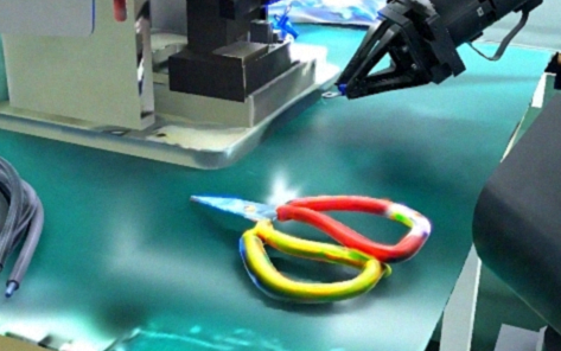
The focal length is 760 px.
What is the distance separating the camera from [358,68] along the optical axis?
0.71m

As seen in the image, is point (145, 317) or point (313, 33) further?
point (313, 33)

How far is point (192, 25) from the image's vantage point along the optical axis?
0.68 metres

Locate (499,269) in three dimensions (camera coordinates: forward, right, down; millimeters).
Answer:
(272, 78, 34)

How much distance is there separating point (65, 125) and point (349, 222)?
0.926 feet

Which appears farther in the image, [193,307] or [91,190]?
[91,190]

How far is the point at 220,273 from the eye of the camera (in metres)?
0.47

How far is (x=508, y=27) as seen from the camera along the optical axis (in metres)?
1.14

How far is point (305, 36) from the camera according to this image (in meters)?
1.06

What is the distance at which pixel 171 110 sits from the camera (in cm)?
69.7

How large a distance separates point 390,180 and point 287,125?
15.1 cm

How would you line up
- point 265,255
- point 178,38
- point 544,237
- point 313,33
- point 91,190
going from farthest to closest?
point 313,33 > point 178,38 > point 91,190 > point 265,255 > point 544,237

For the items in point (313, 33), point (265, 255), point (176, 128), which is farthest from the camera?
point (313, 33)

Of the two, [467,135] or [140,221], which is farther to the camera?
[467,135]

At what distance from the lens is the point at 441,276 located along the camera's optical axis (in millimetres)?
474

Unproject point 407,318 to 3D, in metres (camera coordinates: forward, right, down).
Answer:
(0.432, 0.072, 0.081)

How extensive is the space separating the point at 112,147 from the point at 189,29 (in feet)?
0.42

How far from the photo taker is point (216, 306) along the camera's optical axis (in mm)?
441

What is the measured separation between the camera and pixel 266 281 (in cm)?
44.9

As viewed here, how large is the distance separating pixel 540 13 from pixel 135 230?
0.94 metres

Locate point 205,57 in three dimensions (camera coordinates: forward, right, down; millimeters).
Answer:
(672, -66, -105)

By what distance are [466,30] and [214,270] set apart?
36.3 centimetres

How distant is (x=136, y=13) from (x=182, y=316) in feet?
0.96
